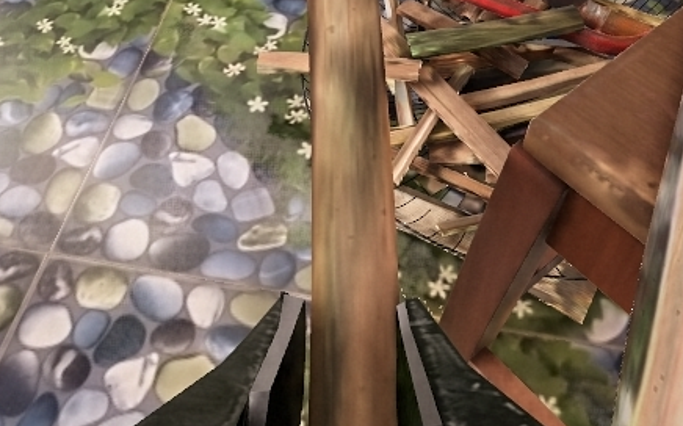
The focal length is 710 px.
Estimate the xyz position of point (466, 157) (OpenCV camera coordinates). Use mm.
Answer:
(122, -55, 695)

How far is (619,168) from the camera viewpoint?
271 mm

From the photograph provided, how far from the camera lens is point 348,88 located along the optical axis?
16.7 centimetres

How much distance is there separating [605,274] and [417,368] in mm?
226

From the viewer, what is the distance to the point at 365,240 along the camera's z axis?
15.3cm

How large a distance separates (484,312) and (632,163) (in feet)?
0.49

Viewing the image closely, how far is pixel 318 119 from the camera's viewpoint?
0.545 feet

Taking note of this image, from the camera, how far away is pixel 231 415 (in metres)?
0.09

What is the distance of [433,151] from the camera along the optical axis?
2.285 feet

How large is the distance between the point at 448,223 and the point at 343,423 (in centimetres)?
53.0

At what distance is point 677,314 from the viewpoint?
0.765 feet

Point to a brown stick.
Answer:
(343, 415)

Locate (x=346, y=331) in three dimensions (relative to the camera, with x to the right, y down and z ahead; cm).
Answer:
(0.1, 2.4, 14.5)

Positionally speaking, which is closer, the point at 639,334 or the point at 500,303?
the point at 639,334

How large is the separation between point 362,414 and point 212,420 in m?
0.06

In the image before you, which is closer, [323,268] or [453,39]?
[323,268]

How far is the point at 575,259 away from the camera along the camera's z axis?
31.7 centimetres

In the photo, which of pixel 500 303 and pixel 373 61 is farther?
pixel 500 303
